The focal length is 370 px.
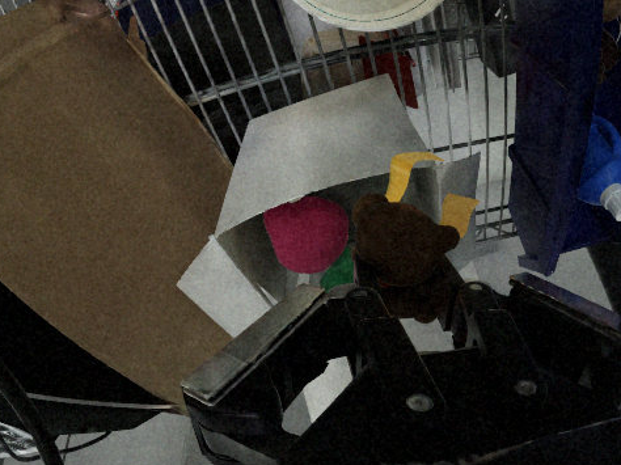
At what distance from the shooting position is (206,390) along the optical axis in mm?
75

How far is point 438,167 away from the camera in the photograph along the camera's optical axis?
0.633 feet

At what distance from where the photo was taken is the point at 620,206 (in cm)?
21.0

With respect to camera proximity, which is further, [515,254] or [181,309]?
[515,254]

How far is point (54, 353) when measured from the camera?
0.195 meters

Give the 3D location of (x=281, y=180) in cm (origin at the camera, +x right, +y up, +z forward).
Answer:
(-1.9, 3.3, 23.2)

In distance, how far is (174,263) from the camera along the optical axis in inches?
11.29

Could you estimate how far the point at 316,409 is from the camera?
0.314 meters

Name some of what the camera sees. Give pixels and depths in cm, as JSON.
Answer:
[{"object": "brown plush toy", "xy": [419, 241], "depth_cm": 13.6}]

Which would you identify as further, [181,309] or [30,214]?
[181,309]

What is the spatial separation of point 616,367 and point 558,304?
0.104 feet

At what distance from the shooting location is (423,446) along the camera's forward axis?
0.215 feet

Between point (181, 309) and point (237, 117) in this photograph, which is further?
point (237, 117)

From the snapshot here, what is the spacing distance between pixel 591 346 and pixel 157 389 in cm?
29.9

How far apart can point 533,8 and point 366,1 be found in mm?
128

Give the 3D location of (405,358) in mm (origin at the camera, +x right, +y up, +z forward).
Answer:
(23, -31, 84)

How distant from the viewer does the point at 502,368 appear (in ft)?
0.246

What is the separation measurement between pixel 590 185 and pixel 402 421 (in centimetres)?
28.0
